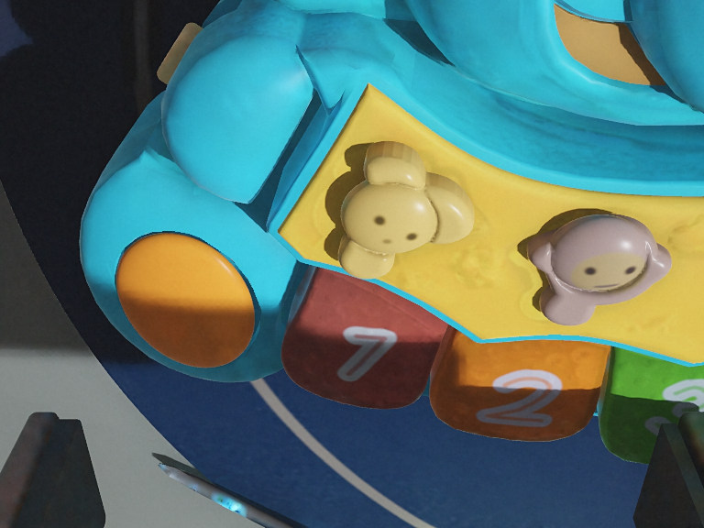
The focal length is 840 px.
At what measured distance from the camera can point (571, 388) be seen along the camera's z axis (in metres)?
0.117

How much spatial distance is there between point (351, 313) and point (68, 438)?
0.041 metres

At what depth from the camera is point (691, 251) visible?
9.5 centimetres

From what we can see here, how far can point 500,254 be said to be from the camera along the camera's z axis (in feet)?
0.323

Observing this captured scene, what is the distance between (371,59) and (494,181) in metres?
0.019

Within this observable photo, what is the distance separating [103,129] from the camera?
5.73 inches

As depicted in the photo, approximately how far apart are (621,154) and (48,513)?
80 mm

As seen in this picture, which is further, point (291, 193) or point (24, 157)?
point (24, 157)

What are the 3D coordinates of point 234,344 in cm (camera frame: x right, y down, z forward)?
(-1.7, 1.2, 12.1)

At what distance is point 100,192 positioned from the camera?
0.367ft

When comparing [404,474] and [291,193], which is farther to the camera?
[404,474]

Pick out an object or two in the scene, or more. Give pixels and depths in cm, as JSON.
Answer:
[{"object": "green screwdriver", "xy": [260, 514], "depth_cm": 19.6}]

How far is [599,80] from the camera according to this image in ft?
0.283

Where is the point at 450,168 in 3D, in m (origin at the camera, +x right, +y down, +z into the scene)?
(0.011, -0.011, 0.093)

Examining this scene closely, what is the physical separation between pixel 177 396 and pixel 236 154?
9.9 cm

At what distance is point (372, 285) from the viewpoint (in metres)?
0.111

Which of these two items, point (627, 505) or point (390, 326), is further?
point (627, 505)

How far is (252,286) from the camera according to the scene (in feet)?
0.381
